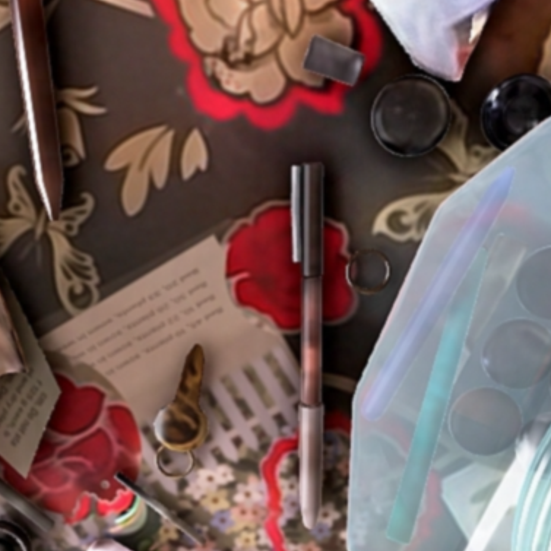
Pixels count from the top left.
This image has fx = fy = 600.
est. distance point (300, 243) to the printed card seen at (13, 420) (inches) ... 4.9
the printed card seen at (13, 420) distance to camera (inches) ... 8.7
estimated 3D distance, point (399, 34) to point (316, 516) (inches) ... 6.9
